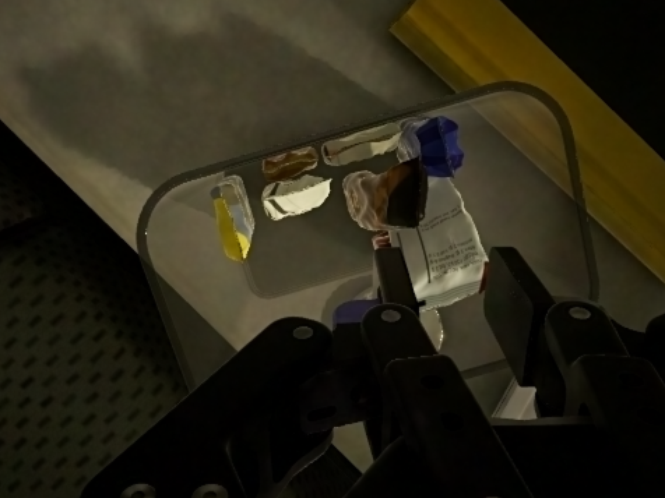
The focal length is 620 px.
the yellow wrapper at [234, 201] camera range: 11 inches
the brown wrapper at [386, 191] observed depth: 11 inches
the white wrapper at [284, 202] observed depth: 11 inches
point [52, 25] z-depth: 13 inches
depth at point [539, 13]: 12 inches
more remote of point [112, 64] and point [322, 197]: Point [112, 64]
farther from camera (point [147, 155] vs point [49, 251]): Point [49, 251]
range to point [450, 201]: 13 inches
